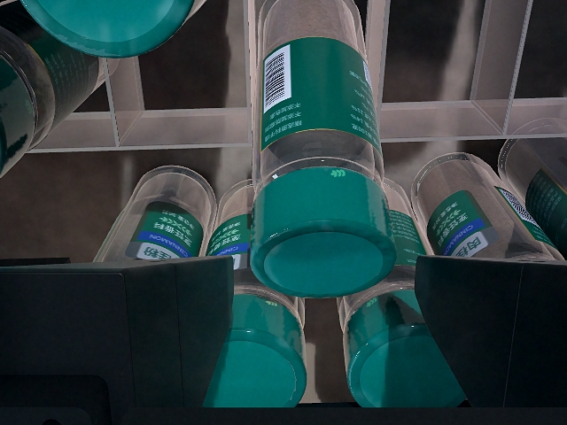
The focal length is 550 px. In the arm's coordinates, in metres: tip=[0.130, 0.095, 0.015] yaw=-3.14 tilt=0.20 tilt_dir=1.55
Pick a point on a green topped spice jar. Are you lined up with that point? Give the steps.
Green topped spice jar: pixel (322, 134)
Where the gripper would land: (322, 255)
Gap right in the image ≈ 0.000 m
Gap up in the image ≈ 0.027 m
Image right, in the arm's axes = (cos(yaw), sin(yaw)) = (cos(-3.14), sin(-3.14)) = (-1.000, -0.002)
Image up, in the arm's axes = (-sin(yaw), cos(yaw)) = (0.002, -1.000)
Move = gap right · image right + gap up · image up = 0.000 · (-1.000, -0.002) + 0.027 · (0.002, -1.000) = (0.000, -0.027) m
New position = tip + move = (0.130, 0.095) + (0.000, -0.027) = (0.130, 0.068) m
Length of the move = √(0.000² + (-0.027)²) = 0.027 m
Lined up (within 0.02 m)? 0.027 ≥ 0.02, so no
